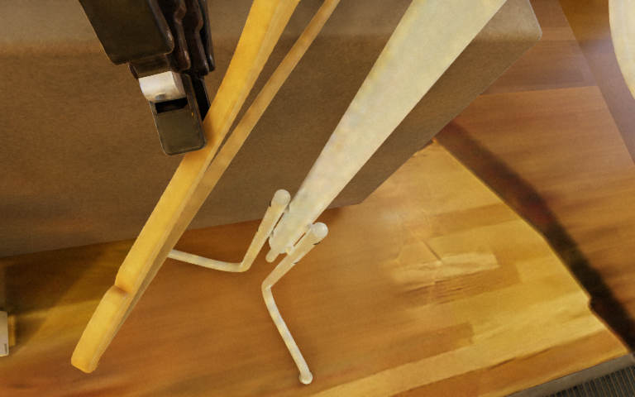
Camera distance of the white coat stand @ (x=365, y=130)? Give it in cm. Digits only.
31.3

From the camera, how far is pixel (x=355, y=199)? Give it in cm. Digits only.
101.6

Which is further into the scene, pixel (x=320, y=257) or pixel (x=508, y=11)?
pixel (x=320, y=257)

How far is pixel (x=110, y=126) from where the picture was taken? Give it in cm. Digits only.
47.3

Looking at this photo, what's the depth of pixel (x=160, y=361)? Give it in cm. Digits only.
90.0

